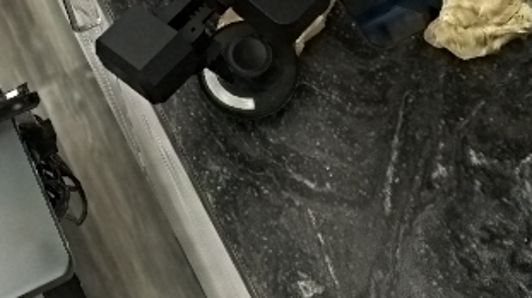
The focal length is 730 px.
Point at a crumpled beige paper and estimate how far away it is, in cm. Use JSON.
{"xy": [484, 31], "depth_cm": 56.4}
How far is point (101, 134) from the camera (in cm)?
152.0
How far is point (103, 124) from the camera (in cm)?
152.8
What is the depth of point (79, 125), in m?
1.529
